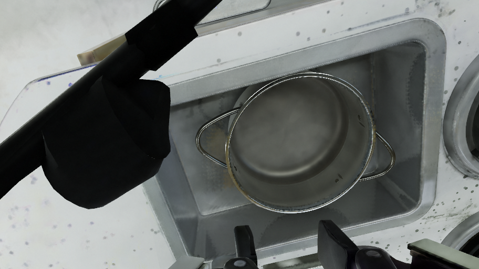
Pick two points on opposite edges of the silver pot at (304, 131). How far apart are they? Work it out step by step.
True size ≈ 12.8 cm
Edges: (230, 176), (368, 102)
Size in the image = √((368 - 230)² + (176 - 102)²) = 157 px
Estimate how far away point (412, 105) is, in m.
0.281
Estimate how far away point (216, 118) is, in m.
0.273
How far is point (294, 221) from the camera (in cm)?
34.5
